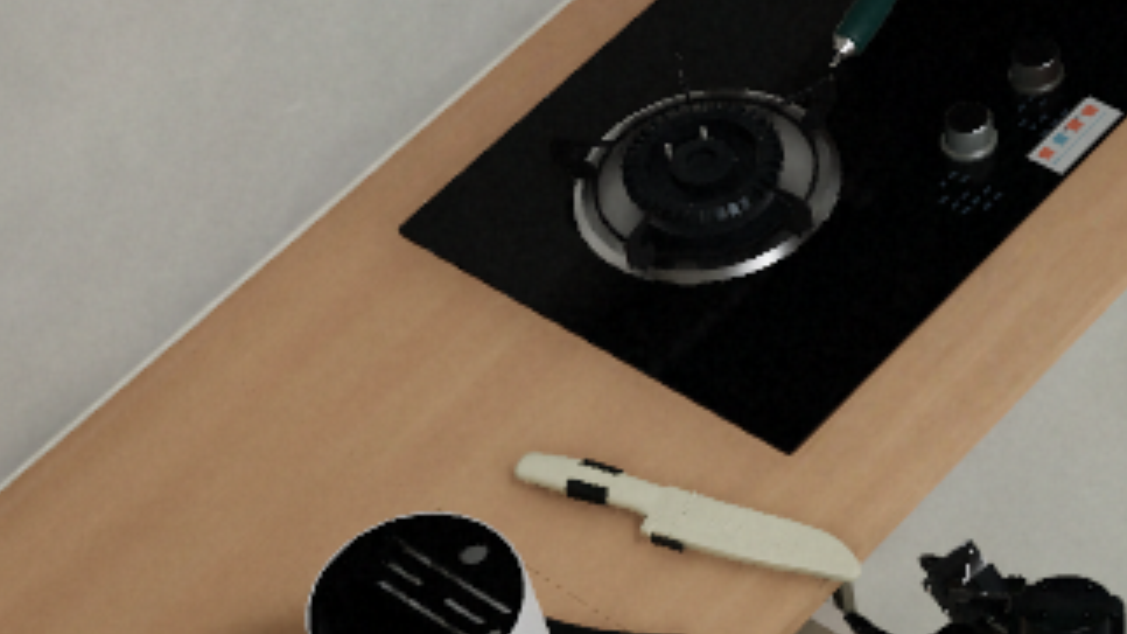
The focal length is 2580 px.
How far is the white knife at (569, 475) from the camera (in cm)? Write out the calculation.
True size ≈ 11.1 cm
Opposite edges: (518, 463), (657, 498)
Apparent size = √((657 − 518)² + (498 − 463)²) = 143 px
Depth = focal length × true size ÷ apparent size = 2580 × 11.1 ÷ 143 = 200.3 cm
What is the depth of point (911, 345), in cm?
195.9
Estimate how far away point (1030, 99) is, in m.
2.08
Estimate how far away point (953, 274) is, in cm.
198.7
